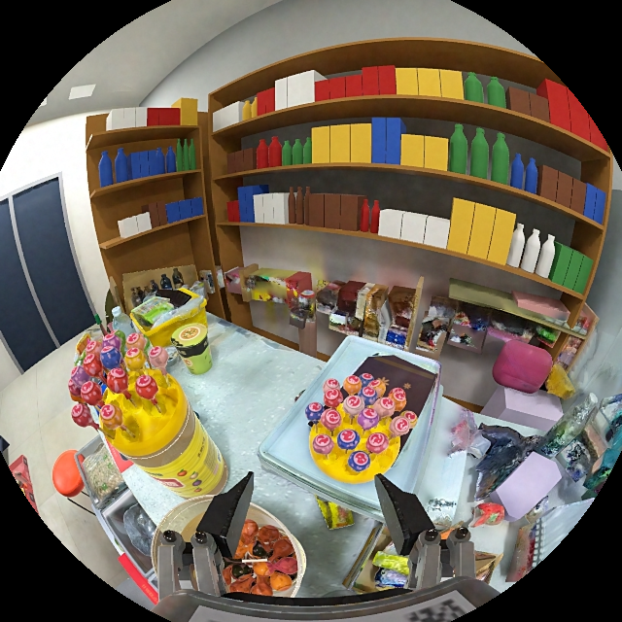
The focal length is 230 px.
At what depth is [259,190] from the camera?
1296mm

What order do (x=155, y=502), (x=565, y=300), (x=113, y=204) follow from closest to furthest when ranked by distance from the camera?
(x=155, y=502) → (x=565, y=300) → (x=113, y=204)

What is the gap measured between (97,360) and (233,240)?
168.6 centimetres

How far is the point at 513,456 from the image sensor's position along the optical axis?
0.981ft

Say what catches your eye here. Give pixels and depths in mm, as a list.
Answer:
- weighing scale (294,447): 314 mm
- yellow lollipop holder (345,433): 232 mm
- yellow lollipop jar (200,466): 266 mm
- green noodle cup (194,348): 538 mm

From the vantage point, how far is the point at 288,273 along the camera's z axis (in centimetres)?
151.9

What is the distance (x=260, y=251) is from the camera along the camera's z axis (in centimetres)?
170.8

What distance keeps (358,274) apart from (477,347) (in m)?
0.823

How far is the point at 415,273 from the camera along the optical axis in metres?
1.185

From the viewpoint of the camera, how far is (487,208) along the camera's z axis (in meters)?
0.690

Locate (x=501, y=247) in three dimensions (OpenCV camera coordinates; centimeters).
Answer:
(78.6, -26.3, 72.3)

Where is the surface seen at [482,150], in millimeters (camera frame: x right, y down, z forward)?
(670, -628, 588)

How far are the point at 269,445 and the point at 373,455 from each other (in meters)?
0.155

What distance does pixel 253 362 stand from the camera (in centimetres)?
64.0

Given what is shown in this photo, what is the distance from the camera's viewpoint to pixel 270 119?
1006 millimetres

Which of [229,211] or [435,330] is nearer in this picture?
[435,330]

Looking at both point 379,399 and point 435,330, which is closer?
point 379,399

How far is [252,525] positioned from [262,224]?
1.368 metres
